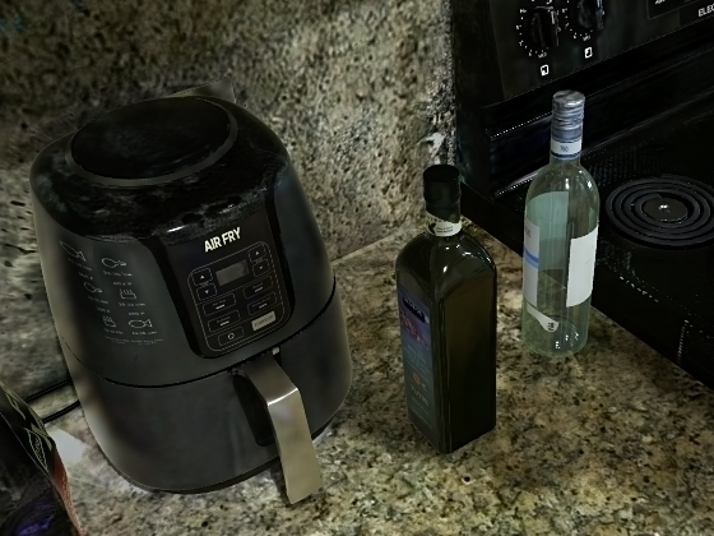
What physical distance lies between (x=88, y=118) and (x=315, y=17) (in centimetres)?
27.2

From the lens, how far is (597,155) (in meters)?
1.187

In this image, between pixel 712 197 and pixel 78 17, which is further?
pixel 712 197

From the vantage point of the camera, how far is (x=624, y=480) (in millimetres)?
820

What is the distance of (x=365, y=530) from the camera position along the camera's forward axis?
31.68 inches

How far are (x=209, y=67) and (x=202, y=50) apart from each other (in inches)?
0.81

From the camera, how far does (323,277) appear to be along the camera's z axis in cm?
79.8

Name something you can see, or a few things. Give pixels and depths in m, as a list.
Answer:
- dark green oil bottle (441, 388): 0.805 m
- clear glass bottle (569, 267): 0.878 m
- black air fryer (170, 282): 0.694 m

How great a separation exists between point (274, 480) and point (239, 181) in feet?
1.058

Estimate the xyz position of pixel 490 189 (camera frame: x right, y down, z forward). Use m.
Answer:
(0.176, -0.103, 1.120)

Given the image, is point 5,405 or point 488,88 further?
point 488,88

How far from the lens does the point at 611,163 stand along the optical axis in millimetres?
1172

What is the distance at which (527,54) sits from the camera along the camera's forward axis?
102.3cm

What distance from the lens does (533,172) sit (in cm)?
114.9

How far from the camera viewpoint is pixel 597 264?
0.994 metres

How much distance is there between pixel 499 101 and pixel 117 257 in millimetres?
536

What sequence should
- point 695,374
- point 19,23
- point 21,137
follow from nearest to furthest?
point 19,23
point 21,137
point 695,374

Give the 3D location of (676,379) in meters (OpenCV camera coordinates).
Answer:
(0.346, 0.121, 0.916)
